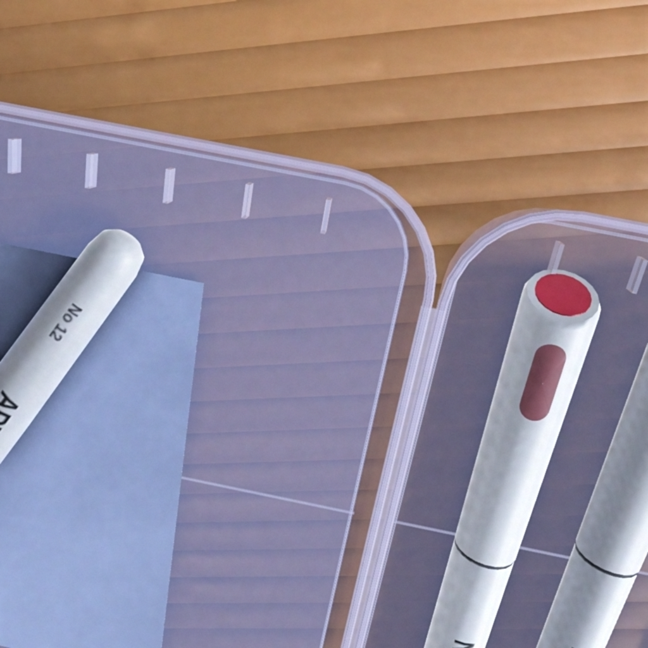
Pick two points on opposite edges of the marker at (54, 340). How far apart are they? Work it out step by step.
Physical size ≈ 1.0 cm
Edges: (29, 322), (77, 357)
Apparent size = √((77 − 29)² + (357 − 322)²) = 59 px
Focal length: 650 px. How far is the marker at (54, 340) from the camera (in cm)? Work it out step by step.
Depth = focal length × physical size / apparent size = 650 × 1.0 / 59 = 11.0 cm
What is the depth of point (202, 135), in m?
0.115
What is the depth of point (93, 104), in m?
0.115
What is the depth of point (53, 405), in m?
0.133
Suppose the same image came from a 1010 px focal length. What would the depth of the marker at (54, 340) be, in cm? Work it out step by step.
Depth = focal length × physical size / apparent size = 1010 × 1.0 / 59 = 17.1 cm
